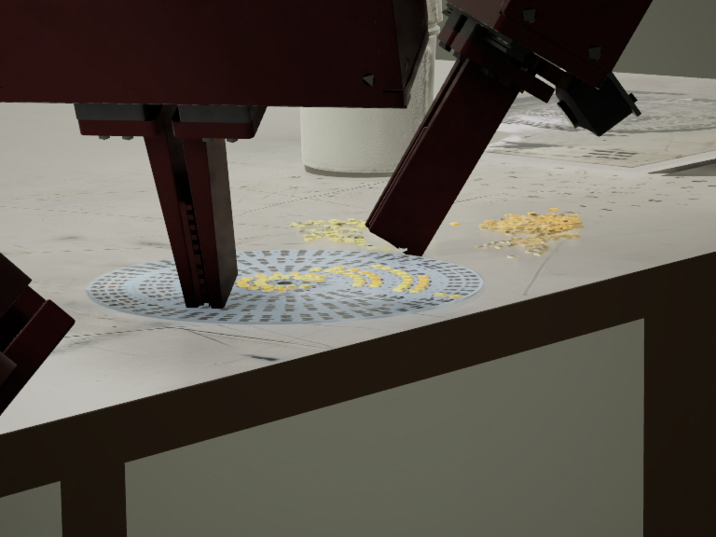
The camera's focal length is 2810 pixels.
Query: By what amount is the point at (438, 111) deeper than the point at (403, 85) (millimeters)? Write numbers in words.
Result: one hundred seventy-five millimetres
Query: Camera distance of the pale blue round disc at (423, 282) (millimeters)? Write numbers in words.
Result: nine hundred eighty-two millimetres
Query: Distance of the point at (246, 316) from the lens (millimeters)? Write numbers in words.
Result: nine hundred thirty-one millimetres
